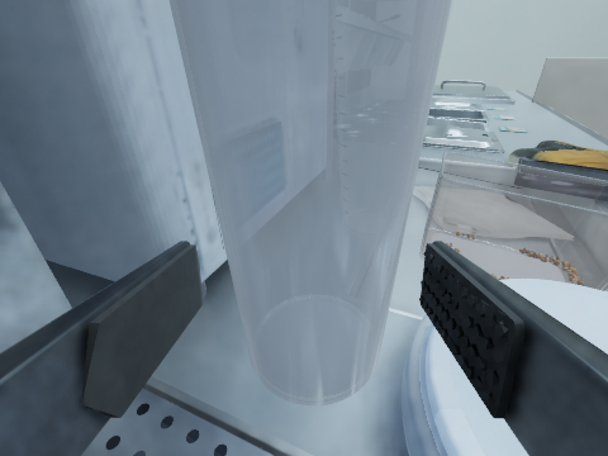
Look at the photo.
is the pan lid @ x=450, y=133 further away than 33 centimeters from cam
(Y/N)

Y

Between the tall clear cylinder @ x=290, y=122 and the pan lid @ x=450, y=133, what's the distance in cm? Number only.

57.1

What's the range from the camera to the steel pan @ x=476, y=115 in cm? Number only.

85.1

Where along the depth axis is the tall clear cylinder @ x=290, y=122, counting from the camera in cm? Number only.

7.0

